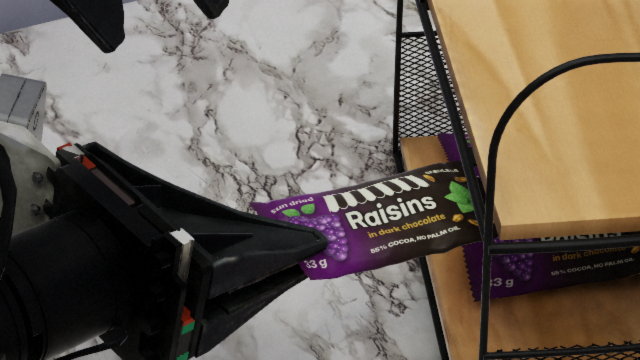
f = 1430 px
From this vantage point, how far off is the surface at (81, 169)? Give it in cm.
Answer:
64.6
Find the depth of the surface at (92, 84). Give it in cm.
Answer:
105.7
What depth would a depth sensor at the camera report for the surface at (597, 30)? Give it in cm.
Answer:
77.1
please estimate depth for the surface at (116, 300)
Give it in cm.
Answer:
62.5
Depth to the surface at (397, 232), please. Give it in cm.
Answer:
70.2
